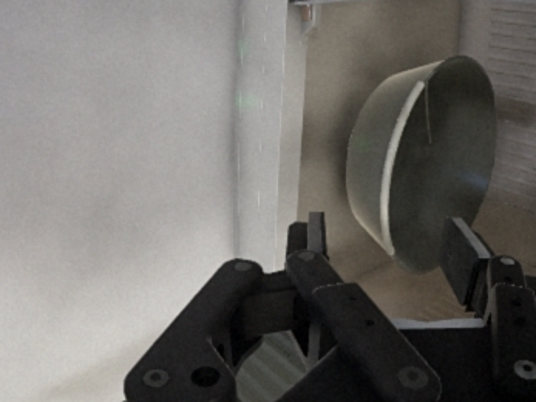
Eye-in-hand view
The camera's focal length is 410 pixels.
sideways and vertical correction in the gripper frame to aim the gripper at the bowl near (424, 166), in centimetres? 7.9 to the right, then 2.9 down
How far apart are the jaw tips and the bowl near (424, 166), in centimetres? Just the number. 23.6
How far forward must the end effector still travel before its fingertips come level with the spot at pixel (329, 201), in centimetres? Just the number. 15.8
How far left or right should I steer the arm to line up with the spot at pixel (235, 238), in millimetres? 83 to the left
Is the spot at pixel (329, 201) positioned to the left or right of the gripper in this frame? left
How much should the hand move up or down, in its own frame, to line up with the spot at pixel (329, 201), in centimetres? 4.5 down
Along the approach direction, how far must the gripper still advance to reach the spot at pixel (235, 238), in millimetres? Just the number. 105
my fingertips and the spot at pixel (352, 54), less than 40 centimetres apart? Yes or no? yes
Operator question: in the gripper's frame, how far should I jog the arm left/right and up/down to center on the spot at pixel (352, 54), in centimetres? 0.1 to the right, then 7.3 up
